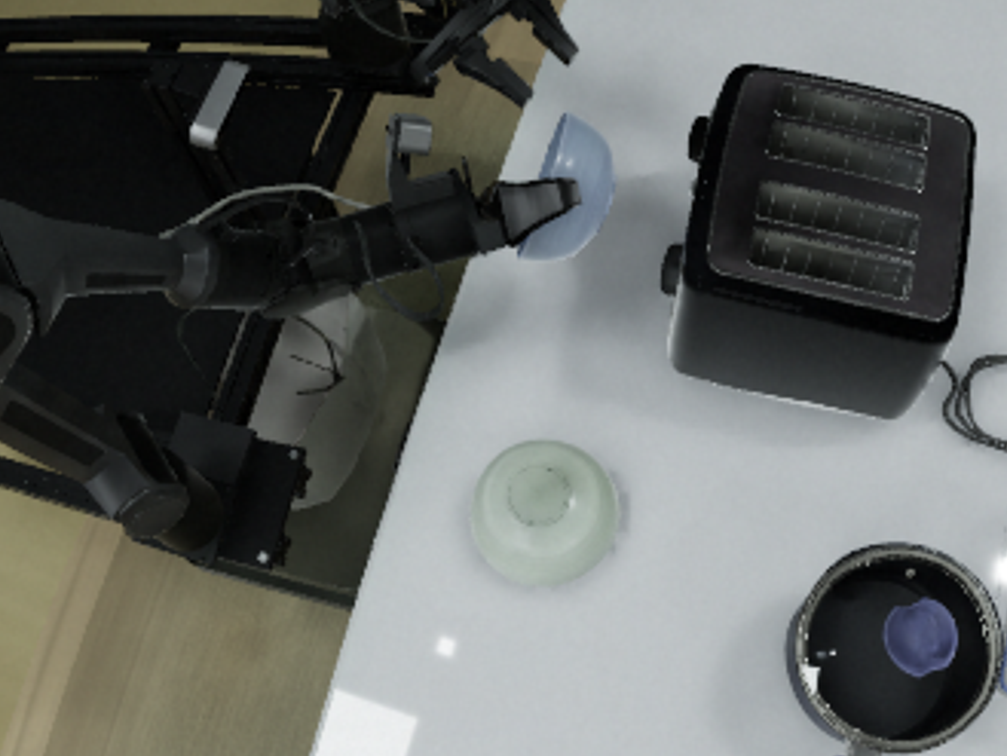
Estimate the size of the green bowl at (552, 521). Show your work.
Real size: about 12.5 cm
Opposite edges: (491, 566), (596, 461)
Apparent size = sqrt((596 - 491)^2 + (566 - 461)^2) = 148 px
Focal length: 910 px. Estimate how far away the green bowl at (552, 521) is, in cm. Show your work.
Distance = focal length * real size / apparent size = 910 * 12.5 / 148 = 76.9 cm
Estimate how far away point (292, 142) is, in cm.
105.2
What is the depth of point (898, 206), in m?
0.711
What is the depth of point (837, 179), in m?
0.723
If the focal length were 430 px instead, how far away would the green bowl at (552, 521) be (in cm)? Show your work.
Distance = focal length * real size / apparent size = 430 * 12.5 / 148 = 36.3 cm
